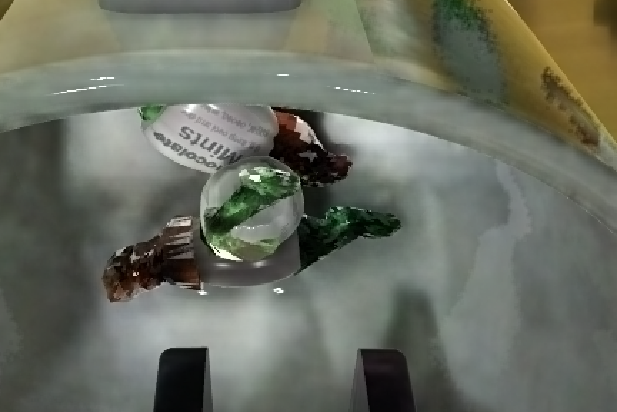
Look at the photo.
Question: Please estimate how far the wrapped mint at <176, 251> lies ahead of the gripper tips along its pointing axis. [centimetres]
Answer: Estimated 3.5 centimetres.

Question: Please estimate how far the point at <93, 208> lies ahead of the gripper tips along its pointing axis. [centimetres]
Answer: Estimated 5.4 centimetres.

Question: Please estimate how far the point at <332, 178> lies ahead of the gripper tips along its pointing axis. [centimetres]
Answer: Estimated 5.0 centimetres.

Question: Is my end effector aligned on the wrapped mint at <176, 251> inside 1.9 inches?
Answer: yes

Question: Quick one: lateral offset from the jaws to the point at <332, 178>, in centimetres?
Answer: 1.3 centimetres to the right or so.

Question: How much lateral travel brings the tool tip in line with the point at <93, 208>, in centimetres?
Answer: Looks like 4.0 centimetres to the left.

